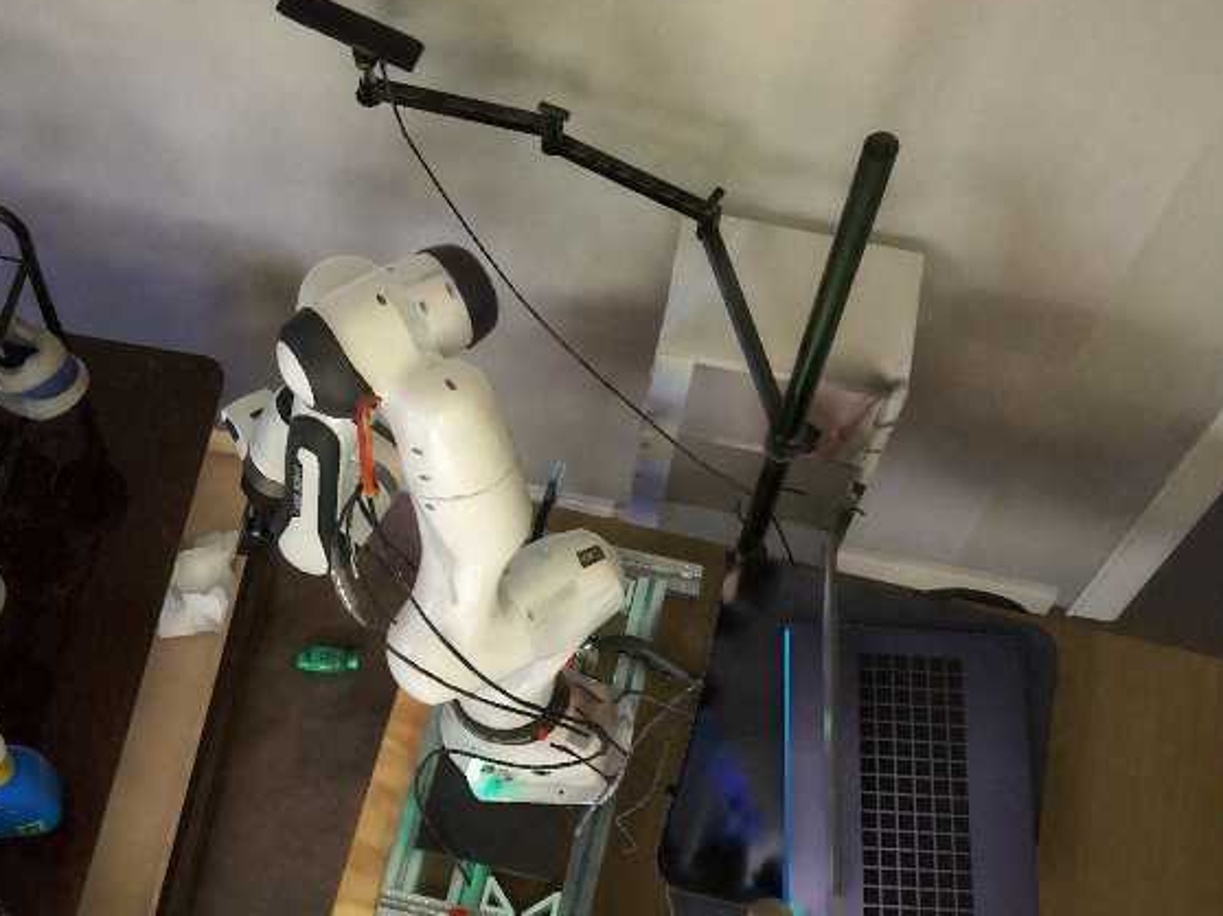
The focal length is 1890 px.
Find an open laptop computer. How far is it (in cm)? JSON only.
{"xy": [895, 807], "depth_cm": 200.9}
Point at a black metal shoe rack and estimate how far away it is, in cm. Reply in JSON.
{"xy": [27, 250], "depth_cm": 214.6}
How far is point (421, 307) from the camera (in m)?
1.770
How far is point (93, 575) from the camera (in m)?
2.325
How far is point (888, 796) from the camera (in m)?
2.014
